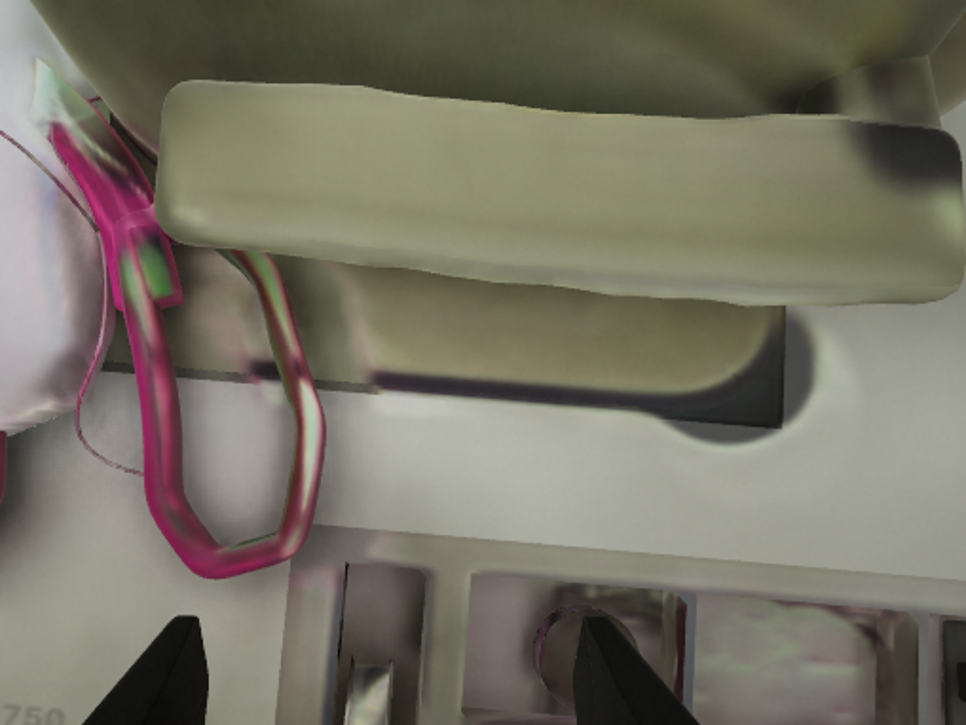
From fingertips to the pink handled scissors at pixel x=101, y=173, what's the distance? Around 4.2 in to the pink handled scissors at pixel x=101, y=173.
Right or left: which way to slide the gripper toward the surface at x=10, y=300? I'm going with left.
